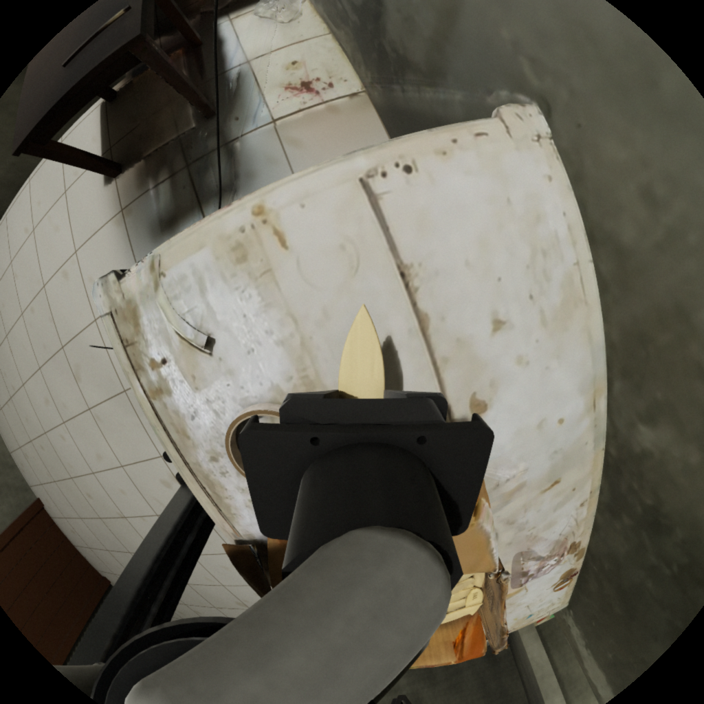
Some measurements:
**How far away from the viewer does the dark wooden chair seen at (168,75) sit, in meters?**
0.413

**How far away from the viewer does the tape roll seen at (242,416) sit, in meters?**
0.266

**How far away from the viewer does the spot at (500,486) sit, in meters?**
0.312

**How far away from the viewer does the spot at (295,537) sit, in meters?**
0.077

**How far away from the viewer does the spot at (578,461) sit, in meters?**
0.308

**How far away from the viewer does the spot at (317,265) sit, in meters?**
0.247

